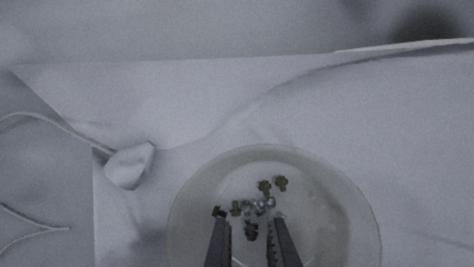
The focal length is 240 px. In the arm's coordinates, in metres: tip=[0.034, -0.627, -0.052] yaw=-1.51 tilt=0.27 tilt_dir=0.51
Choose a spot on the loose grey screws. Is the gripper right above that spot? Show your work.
Loose grey screws: pixel (250, 236)
Where the gripper would land: (250, 232)
Offset right in the picture ~ 0.000 m
Offset up in the picture ~ -0.001 m
Picture right, in the arm's axes = (cos(yaw), sin(yaw)) = (cos(-1.51), sin(-1.51)) = (0.061, -0.998)
Picture up, in the arm's axes = (-sin(yaw), cos(yaw)) = (0.998, 0.061)
Move = offset right * picture right + offset up * picture up = 0.000 * (0.061, -0.998) + (-0.001) * (0.998, 0.061) = (-0.001, 0.000) m
Target = tip + move = (0.034, -0.627) + (-0.001, 0.000) = (0.033, -0.627) m
Length of the move = sqrt((-0.001)**2 + 0.000**2) = 0.001 m
Lined up (within 0.02 m)? 0.001 < 0.02, so yes
